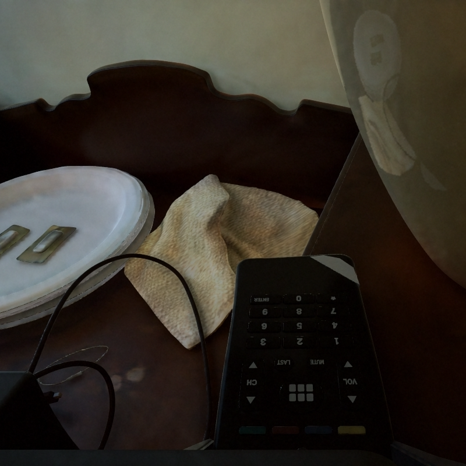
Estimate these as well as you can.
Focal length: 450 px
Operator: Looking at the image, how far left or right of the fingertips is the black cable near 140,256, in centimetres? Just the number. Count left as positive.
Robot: +13.0
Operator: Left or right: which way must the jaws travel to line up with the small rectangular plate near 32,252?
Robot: left
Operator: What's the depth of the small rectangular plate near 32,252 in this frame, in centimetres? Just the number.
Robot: 46.7
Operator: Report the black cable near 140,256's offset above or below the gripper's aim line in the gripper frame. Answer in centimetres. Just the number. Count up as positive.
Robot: -5.2
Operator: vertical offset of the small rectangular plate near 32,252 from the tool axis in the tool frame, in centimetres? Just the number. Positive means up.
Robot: -8.2
